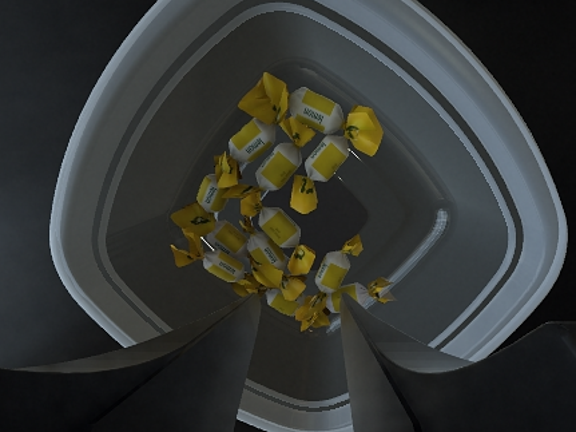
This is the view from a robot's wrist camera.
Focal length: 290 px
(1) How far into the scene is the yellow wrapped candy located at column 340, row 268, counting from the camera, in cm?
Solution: 15.5 centimeters.
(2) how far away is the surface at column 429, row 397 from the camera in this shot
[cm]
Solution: 3.2 centimeters.
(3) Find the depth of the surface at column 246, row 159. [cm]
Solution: 14.8 centimeters.
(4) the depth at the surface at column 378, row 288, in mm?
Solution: 156 millimeters.
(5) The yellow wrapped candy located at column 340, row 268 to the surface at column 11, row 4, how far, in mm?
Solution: 207 millimeters.
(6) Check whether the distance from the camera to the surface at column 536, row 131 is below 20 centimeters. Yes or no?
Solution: Yes.
